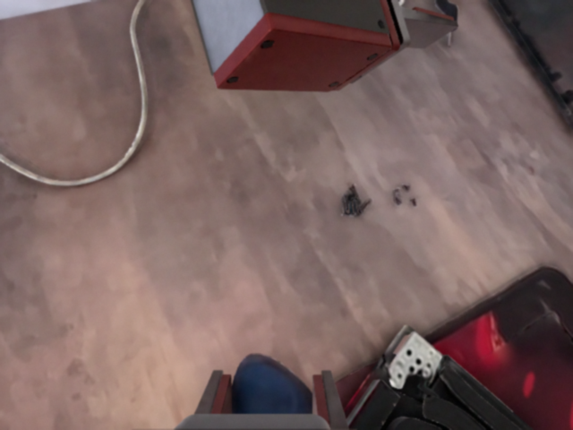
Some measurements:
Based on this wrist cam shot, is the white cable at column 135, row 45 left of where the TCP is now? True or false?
True

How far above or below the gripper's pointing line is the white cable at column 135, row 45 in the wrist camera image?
That's 15.9 cm up, gripper frame.

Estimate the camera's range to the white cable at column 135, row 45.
Around 26.0 cm.

